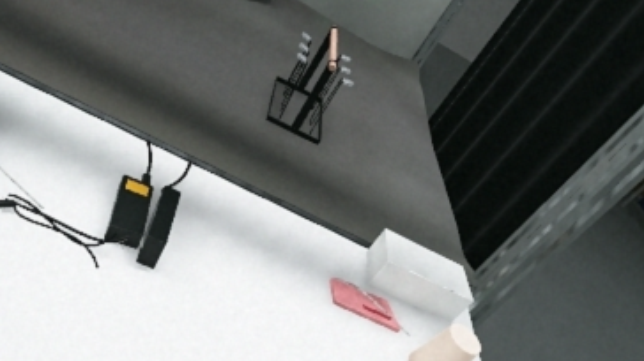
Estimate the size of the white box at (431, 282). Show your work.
True span ~ 20.1 cm
Edge pixels: (366, 251), (472, 302)
Apparent span = sqrt((472 - 366)**2 + (302 - 251)**2) = 118 px
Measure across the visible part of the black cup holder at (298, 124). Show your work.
True span ~ 21.1 cm
Edge pixels: (286, 129), (336, 43)
Apparent span = sqrt((336 - 286)**2 + (129 - 43)**2) = 99 px
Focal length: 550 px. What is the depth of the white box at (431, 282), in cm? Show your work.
Distance = focal length * true span / apparent span = 550 * 20.1 / 118 = 93.7 cm
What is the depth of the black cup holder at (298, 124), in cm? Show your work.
Distance = focal length * true span / apparent span = 550 * 21.1 / 99 = 117.2 cm
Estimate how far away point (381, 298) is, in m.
0.92
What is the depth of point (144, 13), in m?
1.27
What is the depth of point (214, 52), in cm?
130.3
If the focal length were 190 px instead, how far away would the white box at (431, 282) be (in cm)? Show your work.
Distance = focal length * true span / apparent span = 190 * 20.1 / 118 = 32.4 cm
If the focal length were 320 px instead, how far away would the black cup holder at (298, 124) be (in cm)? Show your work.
Distance = focal length * true span / apparent span = 320 * 21.1 / 99 = 68.2 cm
